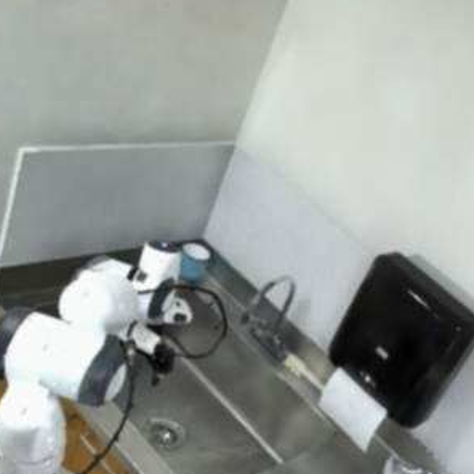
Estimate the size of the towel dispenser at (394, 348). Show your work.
Physical size ≈ 38.2 cm
Edges: (366, 393), (443, 274)
Size in the image = √((443 - 366)² + (393 - 274)²) = 142 px
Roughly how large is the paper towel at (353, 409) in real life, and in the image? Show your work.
Physical size ≈ 19.2 cm
Edges: (326, 382), (374, 430)
Size in the image = √((374 - 326)² + (430 - 382)²) = 68 px
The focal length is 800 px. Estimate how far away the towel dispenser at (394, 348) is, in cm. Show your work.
Depth = focal length · physical size / size in the image = 800 · 38.2 / 142 = 215.2 cm
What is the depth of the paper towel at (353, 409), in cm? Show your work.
Depth = focal length · physical size / size in the image = 800 · 19.2 / 68 = 225.9 cm
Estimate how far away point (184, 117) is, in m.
2.33
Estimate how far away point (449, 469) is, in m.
2.27
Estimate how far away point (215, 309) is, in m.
2.60
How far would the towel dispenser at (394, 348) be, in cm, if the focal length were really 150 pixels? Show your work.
Depth = focal length · physical size / size in the image = 150 · 38.2 / 142 = 40.4 cm
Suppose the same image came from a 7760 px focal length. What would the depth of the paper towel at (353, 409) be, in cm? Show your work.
Depth = focal length · physical size / size in the image = 7760 · 19.2 / 68 = 2191.1 cm
